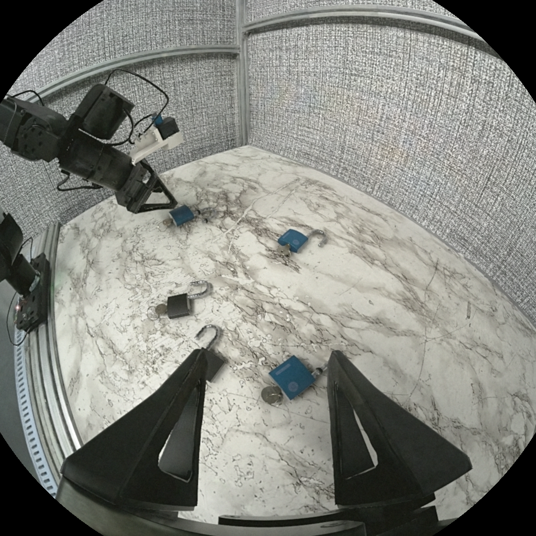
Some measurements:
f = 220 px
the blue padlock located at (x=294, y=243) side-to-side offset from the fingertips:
45 mm to the right
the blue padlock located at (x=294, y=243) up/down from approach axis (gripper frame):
42 mm down
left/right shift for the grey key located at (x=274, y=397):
7 mm to the right
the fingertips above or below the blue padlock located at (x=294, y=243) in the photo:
below
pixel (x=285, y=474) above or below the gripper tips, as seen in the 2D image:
below
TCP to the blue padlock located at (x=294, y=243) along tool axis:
245 mm
